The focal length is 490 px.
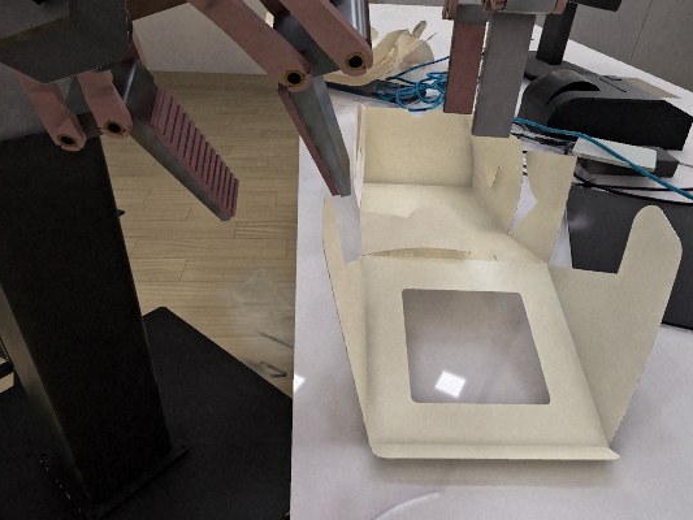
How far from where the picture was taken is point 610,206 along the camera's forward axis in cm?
50.4

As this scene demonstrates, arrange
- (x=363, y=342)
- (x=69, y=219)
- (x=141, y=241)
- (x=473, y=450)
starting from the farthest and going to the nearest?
(x=141, y=241), (x=69, y=219), (x=363, y=342), (x=473, y=450)

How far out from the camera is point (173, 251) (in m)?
1.93

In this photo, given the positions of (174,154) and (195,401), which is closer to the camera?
(174,154)

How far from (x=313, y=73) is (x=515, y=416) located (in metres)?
0.21

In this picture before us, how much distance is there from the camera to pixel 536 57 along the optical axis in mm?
1051

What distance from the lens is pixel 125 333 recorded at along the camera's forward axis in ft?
2.16

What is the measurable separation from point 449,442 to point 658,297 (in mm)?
132

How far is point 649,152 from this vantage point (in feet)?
1.88

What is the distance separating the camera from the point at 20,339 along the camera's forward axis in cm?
57.6

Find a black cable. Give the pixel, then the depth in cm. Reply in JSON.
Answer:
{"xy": [681, 203], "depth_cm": 51.0}

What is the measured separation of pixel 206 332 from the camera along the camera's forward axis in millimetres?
1565

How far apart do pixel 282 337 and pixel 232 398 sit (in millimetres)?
621

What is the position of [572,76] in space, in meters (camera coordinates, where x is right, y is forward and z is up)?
(0.300, 0.660, 0.244)

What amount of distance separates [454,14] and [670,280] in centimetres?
21.4

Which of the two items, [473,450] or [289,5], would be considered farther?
[473,450]

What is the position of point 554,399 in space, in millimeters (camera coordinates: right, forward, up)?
(116, 277, -78)

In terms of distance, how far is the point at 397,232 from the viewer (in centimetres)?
35.2

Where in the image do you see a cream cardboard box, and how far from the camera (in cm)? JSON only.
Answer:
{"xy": [551, 376], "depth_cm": 28.6}
